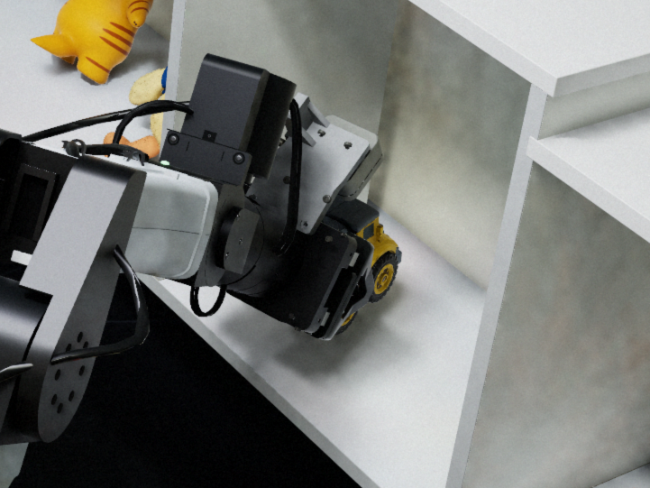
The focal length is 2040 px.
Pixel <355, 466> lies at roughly 1.3 m from the camera.
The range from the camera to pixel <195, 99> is 1.2 m.
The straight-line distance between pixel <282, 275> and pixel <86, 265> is 0.4 m.
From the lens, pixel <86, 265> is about 0.9 m away.
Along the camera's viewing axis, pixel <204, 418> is 1.4 m out.
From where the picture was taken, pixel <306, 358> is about 1.3 m away.
